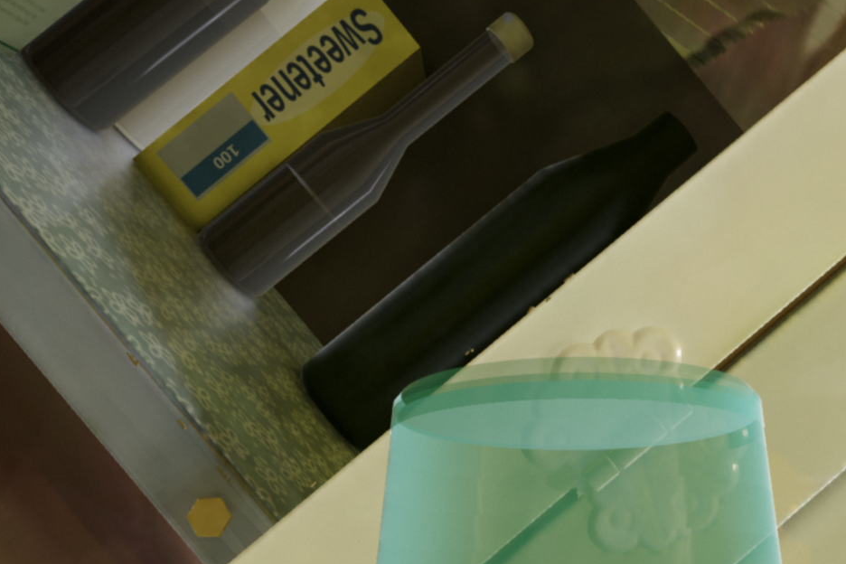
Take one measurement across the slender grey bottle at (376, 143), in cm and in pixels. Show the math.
True size ~ 19.4 cm
Edges: (221, 270), (524, 24)
Apparent size = sqrt((524 - 221)**2 + (270 - 24)**2) = 390 px
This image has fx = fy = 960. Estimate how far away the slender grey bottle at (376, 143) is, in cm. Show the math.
Distance from the camera = focal length * true size / apparent size = 960 * 19.4 / 390 = 47.8 cm
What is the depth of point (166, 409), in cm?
27.4
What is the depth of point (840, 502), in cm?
26.8
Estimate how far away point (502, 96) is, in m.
0.58
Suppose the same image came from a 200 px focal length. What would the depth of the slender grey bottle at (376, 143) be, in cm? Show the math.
Distance from the camera = focal length * true size / apparent size = 200 * 19.4 / 390 = 9.9 cm
